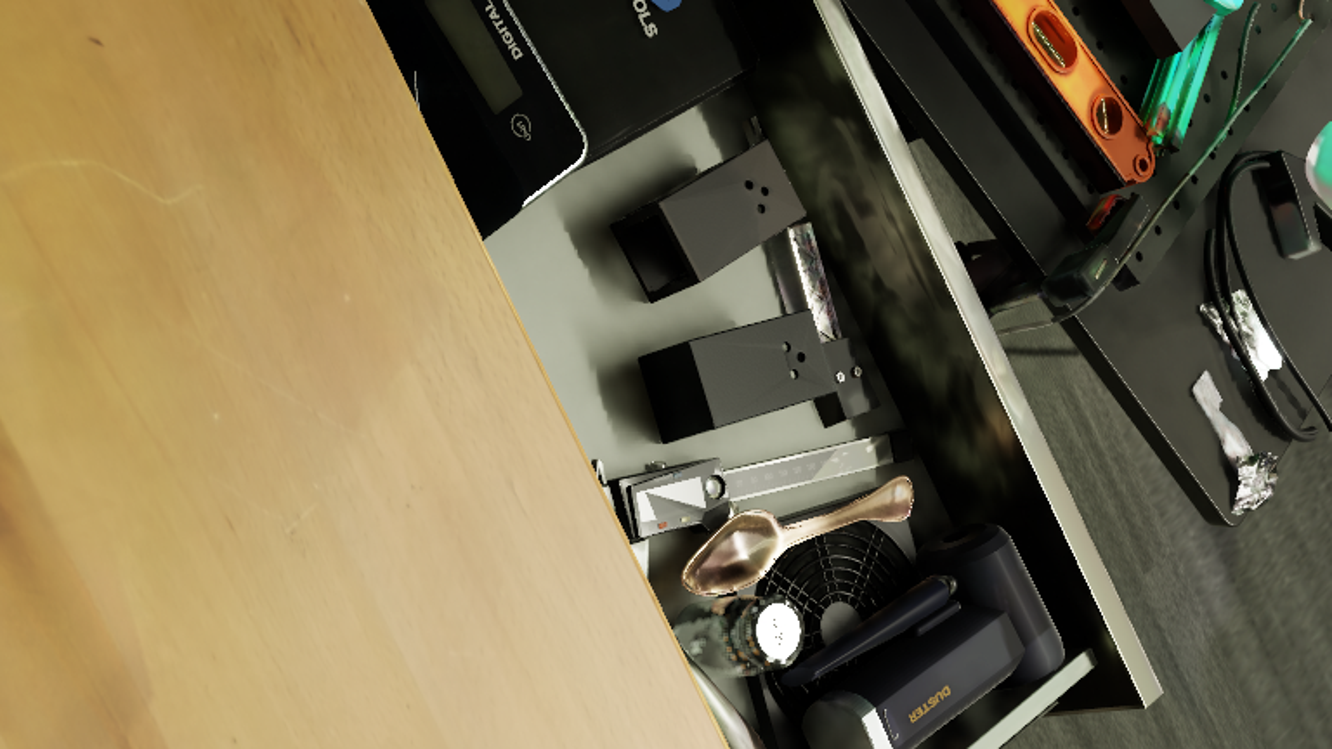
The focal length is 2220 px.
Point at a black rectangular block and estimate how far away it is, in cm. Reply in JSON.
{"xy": [694, 399], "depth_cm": 107.0}
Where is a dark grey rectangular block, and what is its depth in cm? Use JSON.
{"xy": [647, 236], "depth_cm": 111.3}
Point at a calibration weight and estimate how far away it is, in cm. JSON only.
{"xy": [748, 635], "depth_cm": 103.2}
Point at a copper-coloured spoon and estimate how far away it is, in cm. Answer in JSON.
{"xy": [751, 555], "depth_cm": 109.7}
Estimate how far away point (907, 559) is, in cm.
116.5
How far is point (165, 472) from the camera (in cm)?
78.1
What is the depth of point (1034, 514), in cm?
115.7
